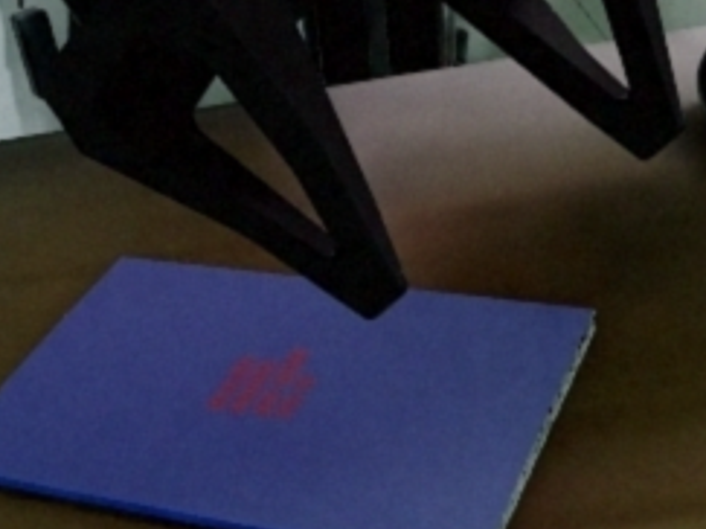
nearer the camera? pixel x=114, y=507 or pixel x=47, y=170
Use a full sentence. Looking at pixel x=114, y=507 and pixel x=47, y=170, the camera sits closer to pixel x=114, y=507.
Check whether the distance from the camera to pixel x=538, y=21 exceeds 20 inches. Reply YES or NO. NO.
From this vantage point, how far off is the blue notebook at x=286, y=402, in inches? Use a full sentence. The blue notebook at x=286, y=402 has a depth from the camera of 22.2 inches.
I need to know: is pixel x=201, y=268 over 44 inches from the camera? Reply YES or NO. NO.
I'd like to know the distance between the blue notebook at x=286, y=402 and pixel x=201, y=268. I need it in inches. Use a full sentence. The blue notebook at x=286, y=402 and pixel x=201, y=268 are 4.4 inches apart.
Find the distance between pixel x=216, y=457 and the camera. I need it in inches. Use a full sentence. The camera's distance to pixel x=216, y=457 comes out to 21.3 inches.
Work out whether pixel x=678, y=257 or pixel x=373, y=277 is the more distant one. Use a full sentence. Of pixel x=678, y=257 and pixel x=373, y=277, the one with the larger depth is pixel x=678, y=257.
